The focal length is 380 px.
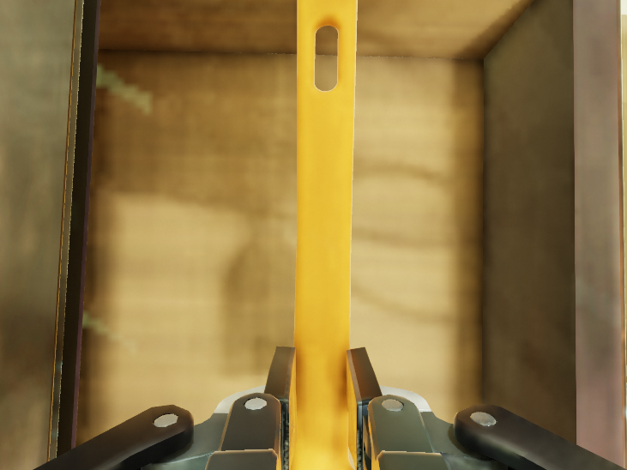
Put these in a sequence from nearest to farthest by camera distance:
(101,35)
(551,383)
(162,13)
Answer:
1. (551,383)
2. (162,13)
3. (101,35)

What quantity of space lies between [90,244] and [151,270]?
0.146 ft

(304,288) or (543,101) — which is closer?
(304,288)

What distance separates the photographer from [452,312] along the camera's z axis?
0.827 ft

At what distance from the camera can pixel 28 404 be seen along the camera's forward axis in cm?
12.0

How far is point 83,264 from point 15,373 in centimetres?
5.2

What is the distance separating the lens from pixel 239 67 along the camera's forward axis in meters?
0.261

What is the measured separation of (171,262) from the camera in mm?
255

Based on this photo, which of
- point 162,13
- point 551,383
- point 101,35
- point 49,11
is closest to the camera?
point 49,11

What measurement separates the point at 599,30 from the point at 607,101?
3.2 centimetres

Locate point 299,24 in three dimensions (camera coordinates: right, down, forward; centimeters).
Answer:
(-0.5, -7.7, 14.1)

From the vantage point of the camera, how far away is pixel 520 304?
0.206m

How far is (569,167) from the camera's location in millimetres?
169

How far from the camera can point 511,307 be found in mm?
215

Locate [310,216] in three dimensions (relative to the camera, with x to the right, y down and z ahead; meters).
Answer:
(-0.001, -0.006, 0.134)

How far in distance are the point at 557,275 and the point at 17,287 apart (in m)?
0.211

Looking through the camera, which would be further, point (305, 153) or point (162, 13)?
point (162, 13)

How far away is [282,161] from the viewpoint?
258 millimetres

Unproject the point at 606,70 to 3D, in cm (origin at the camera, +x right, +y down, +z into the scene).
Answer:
(12.9, -7.2, 16.8)

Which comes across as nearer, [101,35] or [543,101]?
[543,101]

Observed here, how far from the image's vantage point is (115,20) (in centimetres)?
22.9

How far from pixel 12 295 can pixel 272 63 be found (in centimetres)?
20.8

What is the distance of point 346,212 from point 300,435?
0.077 m
